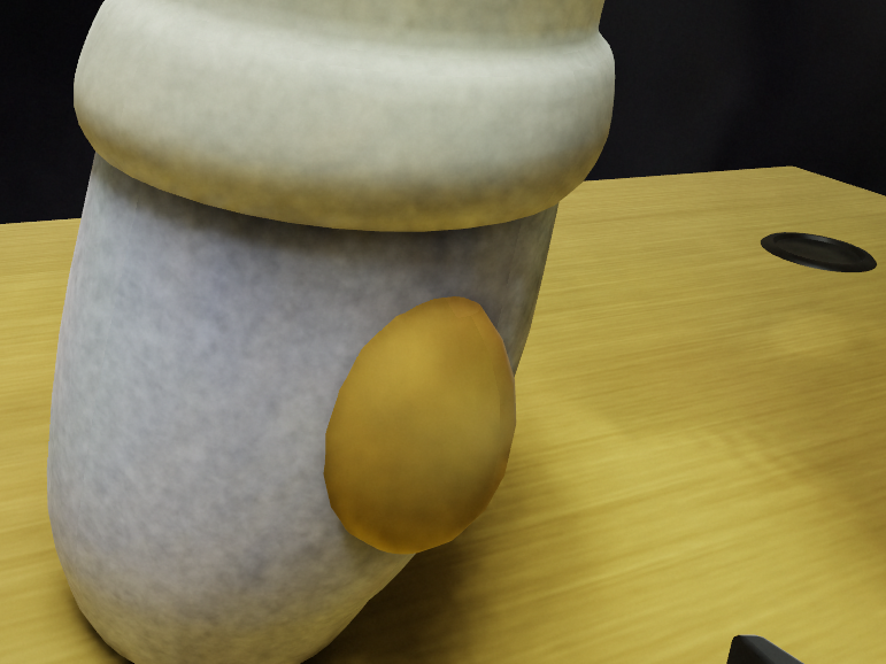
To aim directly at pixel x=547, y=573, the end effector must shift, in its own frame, down.
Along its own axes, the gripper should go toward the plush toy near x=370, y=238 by 0.006 meters right and 0.027 meters up.
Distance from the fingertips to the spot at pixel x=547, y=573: 0.154 meters.
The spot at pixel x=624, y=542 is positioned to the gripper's right.
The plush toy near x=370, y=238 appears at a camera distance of 0.160 meters.
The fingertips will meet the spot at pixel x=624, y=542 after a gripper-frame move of 0.077 meters right, 0.085 meters down and 0.133 meters forward.
